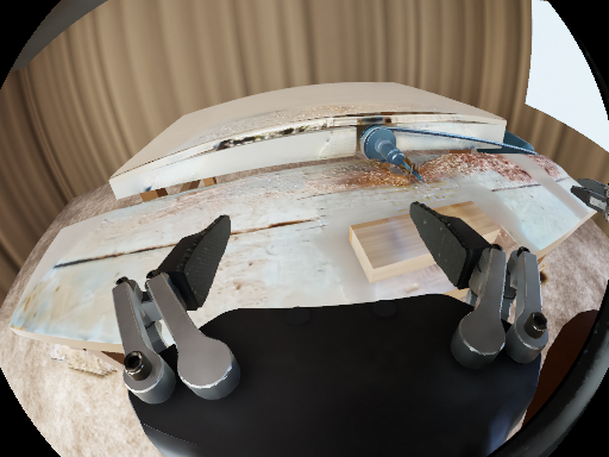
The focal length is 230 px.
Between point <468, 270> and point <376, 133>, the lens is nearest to point <468, 270>.
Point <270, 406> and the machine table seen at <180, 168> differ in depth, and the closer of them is point <270, 406>.
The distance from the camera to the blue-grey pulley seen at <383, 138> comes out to 53.4 cm.
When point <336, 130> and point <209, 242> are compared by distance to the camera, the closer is point <209, 242>.
